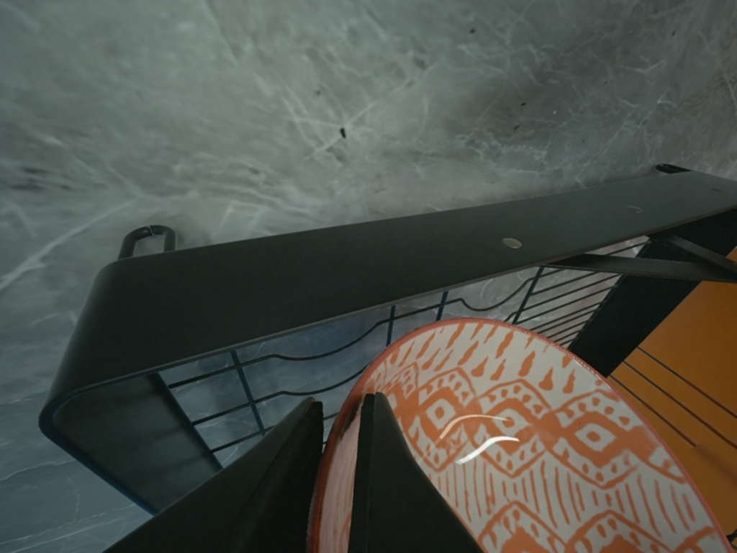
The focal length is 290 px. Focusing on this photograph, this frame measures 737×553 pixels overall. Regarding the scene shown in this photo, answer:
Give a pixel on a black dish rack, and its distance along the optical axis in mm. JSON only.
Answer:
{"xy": [99, 393], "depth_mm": 87}

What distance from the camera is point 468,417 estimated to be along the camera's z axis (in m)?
0.126

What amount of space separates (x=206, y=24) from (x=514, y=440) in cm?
18.8

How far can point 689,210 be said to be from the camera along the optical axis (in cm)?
16.5

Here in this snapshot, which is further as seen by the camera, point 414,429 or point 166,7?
point 414,429

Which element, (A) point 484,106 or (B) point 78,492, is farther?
(B) point 78,492

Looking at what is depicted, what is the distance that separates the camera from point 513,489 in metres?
0.117

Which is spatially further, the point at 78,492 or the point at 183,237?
the point at 78,492

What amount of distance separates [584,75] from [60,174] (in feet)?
0.808

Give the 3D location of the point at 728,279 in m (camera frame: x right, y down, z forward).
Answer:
(0.156, 0.001, 0.128)

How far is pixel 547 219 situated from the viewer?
0.146m

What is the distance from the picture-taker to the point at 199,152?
0.368 feet

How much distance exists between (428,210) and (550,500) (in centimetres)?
14.3

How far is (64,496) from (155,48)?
0.878 feet

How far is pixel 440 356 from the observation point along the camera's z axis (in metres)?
0.111

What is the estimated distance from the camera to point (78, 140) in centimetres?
9.7

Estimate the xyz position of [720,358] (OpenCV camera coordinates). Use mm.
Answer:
(517, 121, 433)

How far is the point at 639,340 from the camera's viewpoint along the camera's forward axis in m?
0.307
